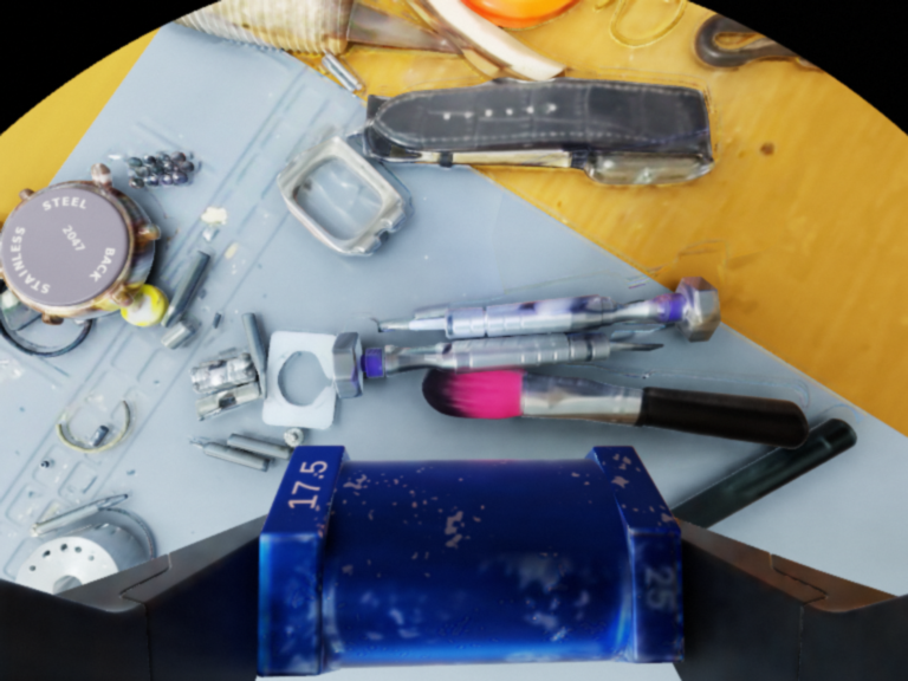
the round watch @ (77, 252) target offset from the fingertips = left: 0.119 metres, up: 0.068 metres, forward: 0.044 metres
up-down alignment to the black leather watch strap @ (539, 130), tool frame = up: 0.108 metres
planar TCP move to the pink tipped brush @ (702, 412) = right: 0.078 metres, up: 0.018 metres
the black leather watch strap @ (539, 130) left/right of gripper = right
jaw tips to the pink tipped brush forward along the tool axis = 0.040 metres
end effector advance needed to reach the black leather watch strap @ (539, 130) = 0.054 metres
